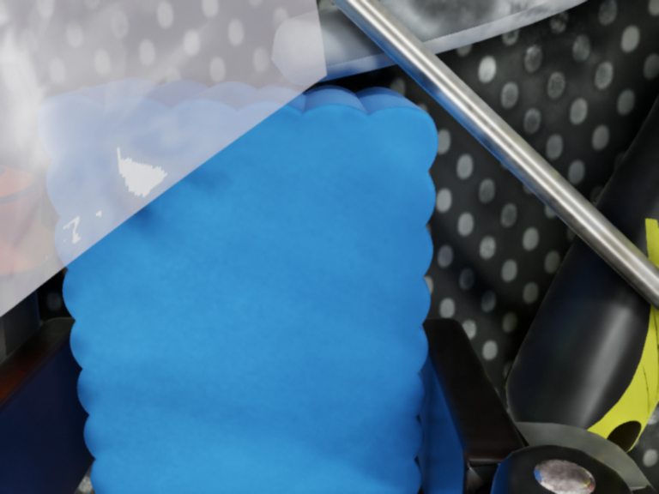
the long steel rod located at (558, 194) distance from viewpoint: 81 mm
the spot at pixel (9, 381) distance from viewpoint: 76 mm
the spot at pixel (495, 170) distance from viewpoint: 102 mm
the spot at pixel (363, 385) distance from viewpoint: 82 mm
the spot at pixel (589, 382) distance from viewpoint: 91 mm
